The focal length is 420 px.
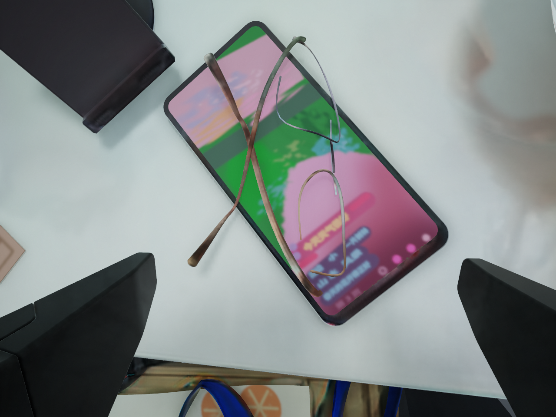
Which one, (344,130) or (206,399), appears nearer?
(344,130)

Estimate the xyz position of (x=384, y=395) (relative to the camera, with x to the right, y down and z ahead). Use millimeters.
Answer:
(98, 172, 382)

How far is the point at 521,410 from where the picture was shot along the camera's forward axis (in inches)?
3.45

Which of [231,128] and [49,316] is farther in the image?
[231,128]

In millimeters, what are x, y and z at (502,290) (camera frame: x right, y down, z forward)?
(50, 18, 92)

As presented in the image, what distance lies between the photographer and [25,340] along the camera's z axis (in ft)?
0.210

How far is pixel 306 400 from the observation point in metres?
0.380

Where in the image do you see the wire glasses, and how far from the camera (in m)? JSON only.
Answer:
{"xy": [197, 253], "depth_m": 0.204}

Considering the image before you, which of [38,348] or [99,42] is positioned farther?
[99,42]

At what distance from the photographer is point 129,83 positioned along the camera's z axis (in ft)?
0.756

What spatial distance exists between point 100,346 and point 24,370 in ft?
0.070

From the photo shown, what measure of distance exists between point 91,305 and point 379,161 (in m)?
0.168

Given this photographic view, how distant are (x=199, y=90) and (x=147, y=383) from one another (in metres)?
0.331

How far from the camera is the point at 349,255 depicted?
214 millimetres

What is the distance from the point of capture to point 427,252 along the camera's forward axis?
0.205 metres

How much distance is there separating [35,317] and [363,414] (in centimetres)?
37.6

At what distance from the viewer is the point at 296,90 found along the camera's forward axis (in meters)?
0.229

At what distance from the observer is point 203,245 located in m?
0.208
